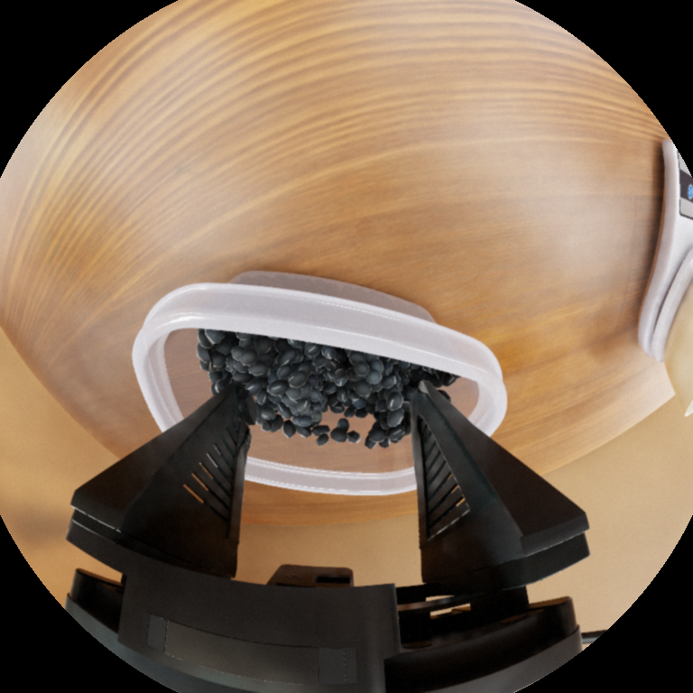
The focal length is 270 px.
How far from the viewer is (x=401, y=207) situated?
0.12m

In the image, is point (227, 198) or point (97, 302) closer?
point (227, 198)

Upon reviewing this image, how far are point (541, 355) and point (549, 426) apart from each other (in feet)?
0.47

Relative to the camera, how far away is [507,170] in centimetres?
10.0

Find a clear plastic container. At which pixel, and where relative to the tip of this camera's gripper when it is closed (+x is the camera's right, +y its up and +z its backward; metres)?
(420, 341), offset (0.028, 0.019, 0.030)

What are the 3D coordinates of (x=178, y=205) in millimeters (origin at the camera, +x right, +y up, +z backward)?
(-93, 78, -112)

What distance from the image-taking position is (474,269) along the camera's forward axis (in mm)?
138

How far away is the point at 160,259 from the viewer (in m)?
0.13

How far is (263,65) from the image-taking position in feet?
0.23

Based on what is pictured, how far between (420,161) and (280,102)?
0.241 ft

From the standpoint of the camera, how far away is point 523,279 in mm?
139

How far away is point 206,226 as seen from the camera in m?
0.12

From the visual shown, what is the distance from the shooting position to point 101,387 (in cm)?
20.8

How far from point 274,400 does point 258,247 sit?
89mm

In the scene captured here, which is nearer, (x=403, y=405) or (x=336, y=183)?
(x=336, y=183)

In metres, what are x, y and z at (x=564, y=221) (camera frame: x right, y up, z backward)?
(0.135, 0.077, -0.112)

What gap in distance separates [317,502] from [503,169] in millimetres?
438
